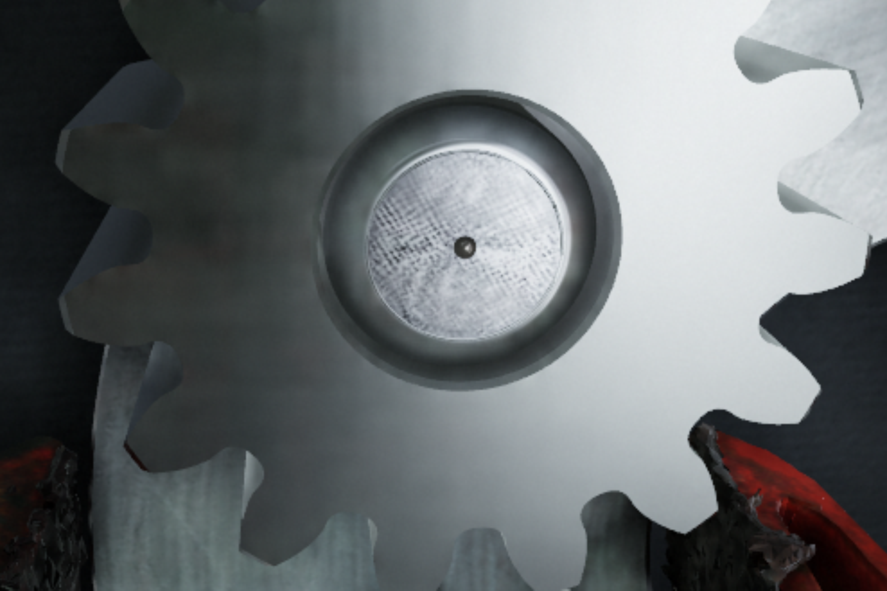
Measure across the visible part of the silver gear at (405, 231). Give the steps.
True span: about 4.1 cm
Endpoints: (95, 231), (866, 231)
Apparent span = 866 - 95 = 771 px
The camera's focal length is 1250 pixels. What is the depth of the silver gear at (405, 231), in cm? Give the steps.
Depth = focal length * true span / apparent span = 1250 * 4.1 / 771 = 6.6 cm
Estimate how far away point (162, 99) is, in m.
0.070
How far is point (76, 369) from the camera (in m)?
0.111
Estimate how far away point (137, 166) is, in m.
0.062
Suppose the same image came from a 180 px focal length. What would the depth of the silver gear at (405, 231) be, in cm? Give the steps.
Depth = focal length * true span / apparent span = 180 * 4.1 / 771 = 1.0 cm
